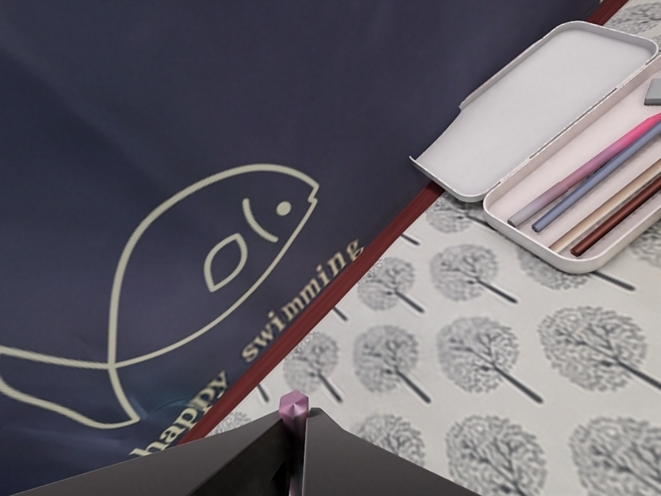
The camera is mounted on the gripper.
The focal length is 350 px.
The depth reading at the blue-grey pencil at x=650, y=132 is 246 mm.
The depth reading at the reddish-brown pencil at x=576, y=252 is 227 mm.
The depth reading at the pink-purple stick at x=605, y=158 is 255 mm.
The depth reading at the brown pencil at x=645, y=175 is 236 mm.
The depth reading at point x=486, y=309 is 241 mm.
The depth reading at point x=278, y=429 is 73 mm.
